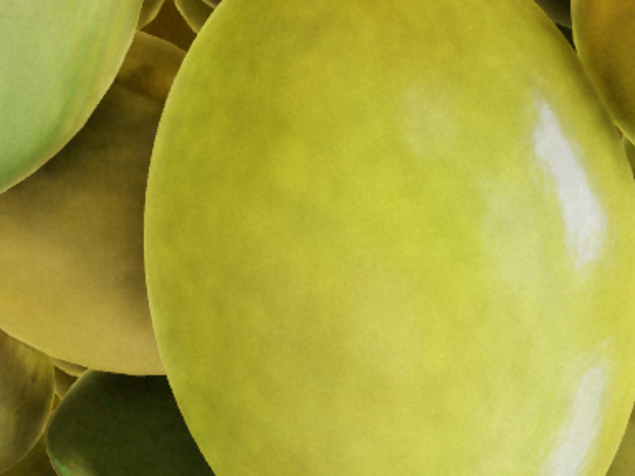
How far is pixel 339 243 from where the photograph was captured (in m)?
0.143

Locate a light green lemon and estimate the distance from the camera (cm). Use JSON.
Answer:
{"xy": [472, 324], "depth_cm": 14.4}

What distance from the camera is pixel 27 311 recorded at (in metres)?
0.193

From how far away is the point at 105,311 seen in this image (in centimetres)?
19.1

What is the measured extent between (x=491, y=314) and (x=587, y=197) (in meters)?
0.018

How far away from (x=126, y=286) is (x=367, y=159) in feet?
0.188

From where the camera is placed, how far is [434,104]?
14.4 centimetres

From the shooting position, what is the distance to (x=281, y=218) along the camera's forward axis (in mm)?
145

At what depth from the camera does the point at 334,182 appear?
14.3 cm

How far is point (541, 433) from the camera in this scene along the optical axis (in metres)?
0.150

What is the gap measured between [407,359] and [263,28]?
0.039m

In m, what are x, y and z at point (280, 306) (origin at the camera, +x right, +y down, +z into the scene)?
(-0.004, 0.007, 0.146)

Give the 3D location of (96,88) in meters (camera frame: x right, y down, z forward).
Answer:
(-0.026, -0.017, 0.164)

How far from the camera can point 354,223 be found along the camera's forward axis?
0.143 meters
